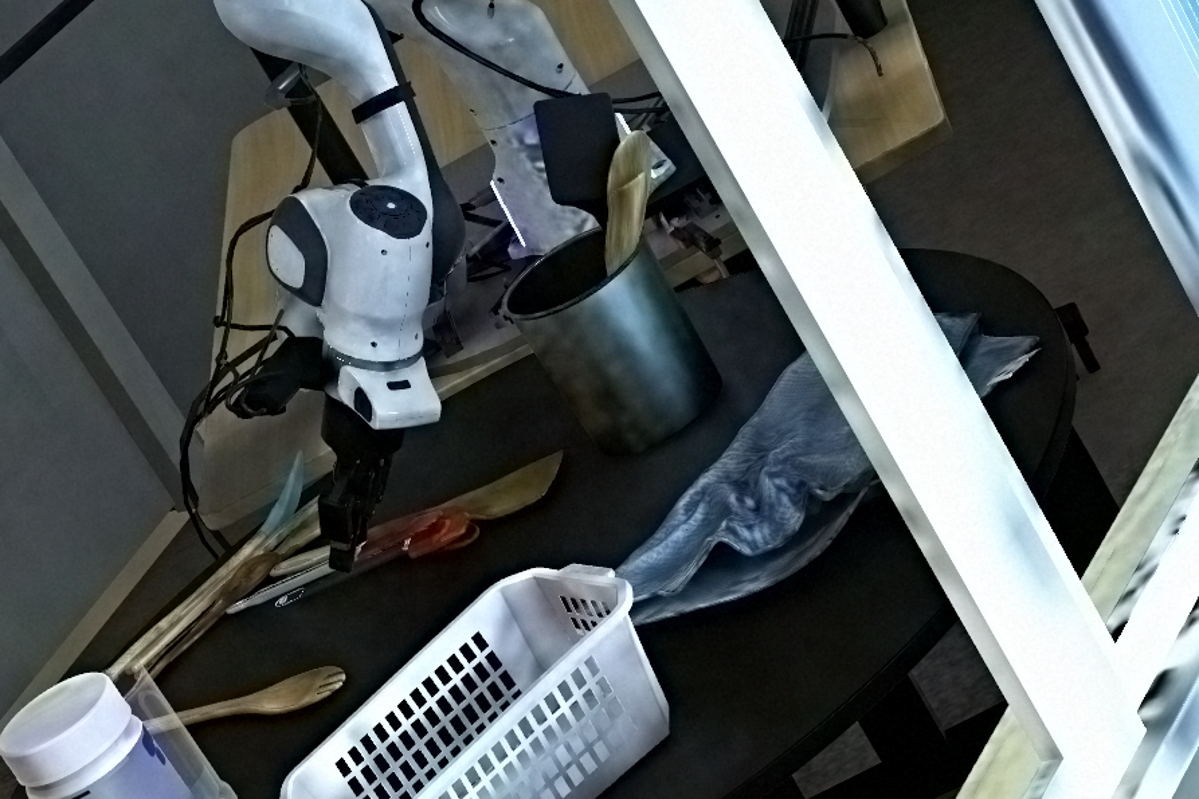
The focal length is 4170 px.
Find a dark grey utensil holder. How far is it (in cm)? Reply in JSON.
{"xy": [618, 356], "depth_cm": 362.5}
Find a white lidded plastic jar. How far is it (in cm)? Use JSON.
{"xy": [63, 768], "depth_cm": 330.5}
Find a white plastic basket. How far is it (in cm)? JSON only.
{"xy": [541, 778], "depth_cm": 326.2}
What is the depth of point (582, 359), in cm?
363.1
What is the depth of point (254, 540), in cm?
395.2
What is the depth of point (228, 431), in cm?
436.1
